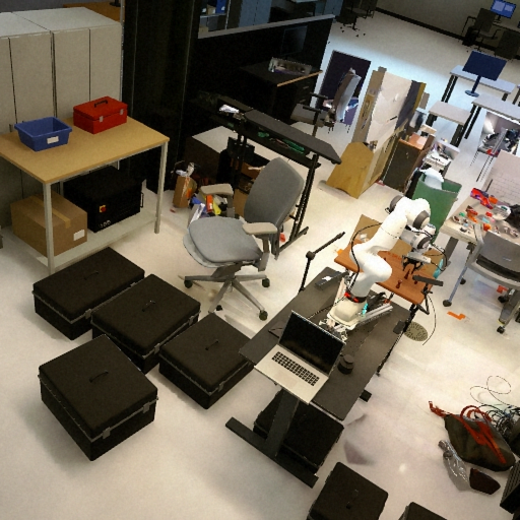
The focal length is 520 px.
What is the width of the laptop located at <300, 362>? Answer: The breadth of the laptop located at <300, 362> is about 0.31 m.
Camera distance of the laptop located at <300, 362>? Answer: From the lens, the laptop located at <300, 362> is about 2.60 m away.
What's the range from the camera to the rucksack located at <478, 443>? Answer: From where the picture was taken, the rucksack located at <478, 443> is about 3.18 m away.
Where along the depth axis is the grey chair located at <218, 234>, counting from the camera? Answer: The distance between the lens and the grey chair located at <218, 234> is 3.67 m.
